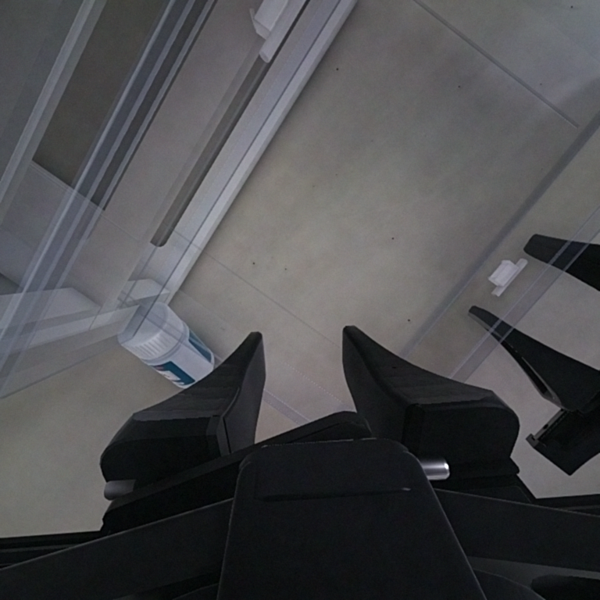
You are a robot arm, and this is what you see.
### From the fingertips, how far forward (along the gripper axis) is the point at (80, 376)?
10.2 cm

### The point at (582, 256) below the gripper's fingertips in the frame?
No

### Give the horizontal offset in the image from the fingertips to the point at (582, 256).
Right by 17.0 cm

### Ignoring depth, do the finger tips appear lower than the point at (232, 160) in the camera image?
Yes

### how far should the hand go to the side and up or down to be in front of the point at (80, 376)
Left by 20.5 cm, down by 9.4 cm

